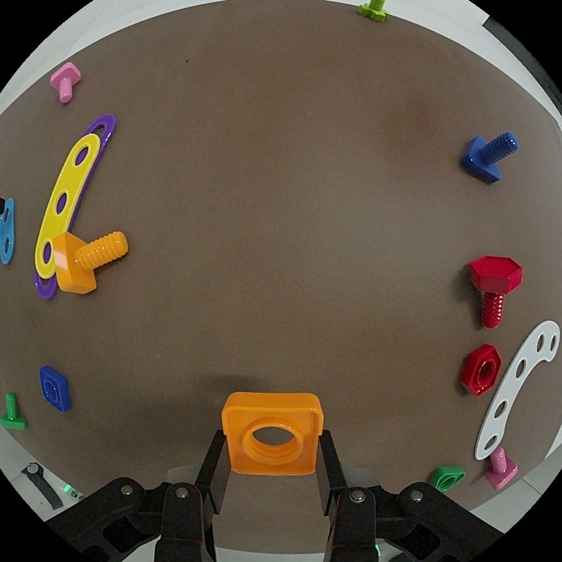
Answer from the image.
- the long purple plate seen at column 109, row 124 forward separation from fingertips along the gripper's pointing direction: 0.068 meters.
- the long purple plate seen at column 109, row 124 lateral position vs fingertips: Left 0.171 meters.
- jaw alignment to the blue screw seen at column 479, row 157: Right 0.193 meters and up 0.194 meters.
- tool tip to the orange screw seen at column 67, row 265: 0.173 meters.
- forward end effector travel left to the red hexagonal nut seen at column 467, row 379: 0.050 meters.
